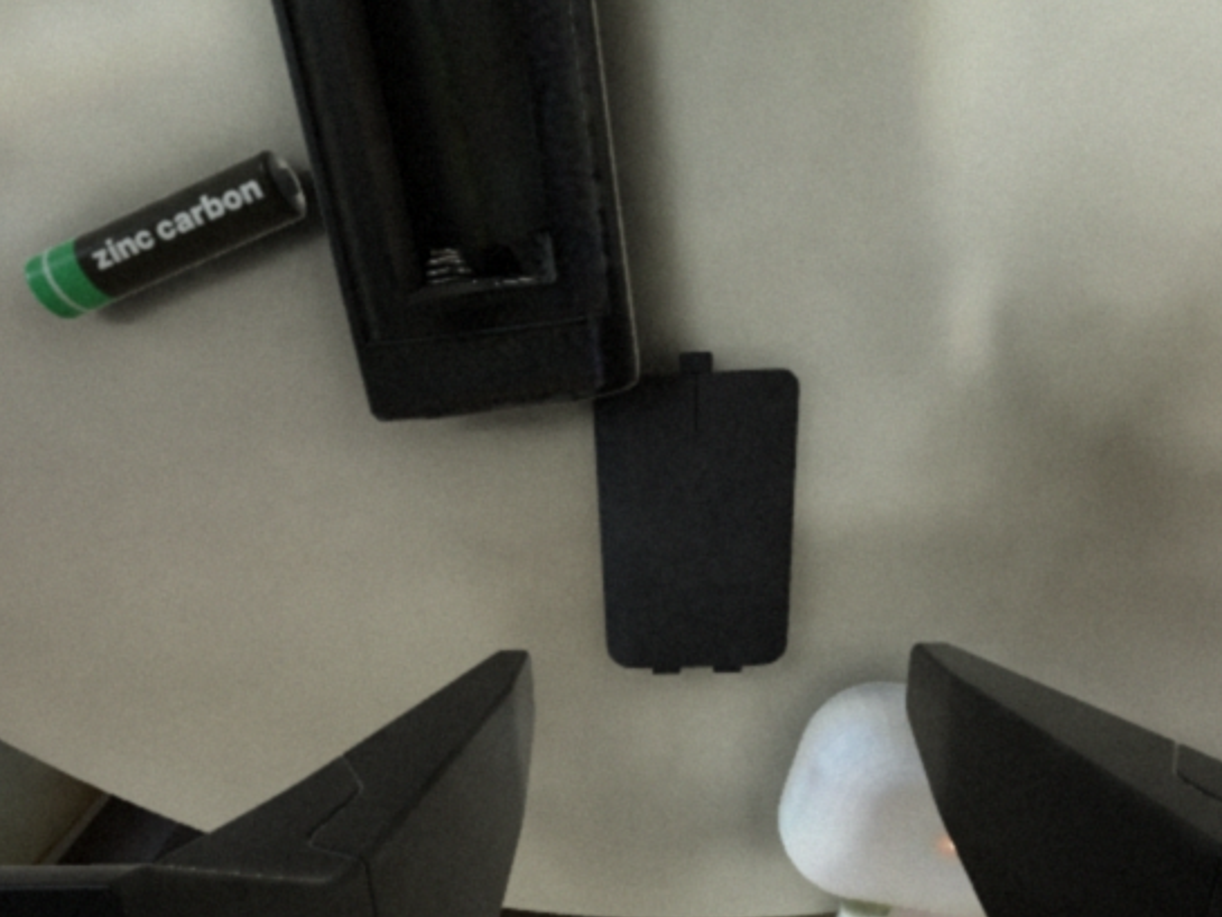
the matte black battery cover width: 3 centimeters.
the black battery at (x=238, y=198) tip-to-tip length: 4 centimeters.
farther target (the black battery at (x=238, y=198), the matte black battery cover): The matte black battery cover.
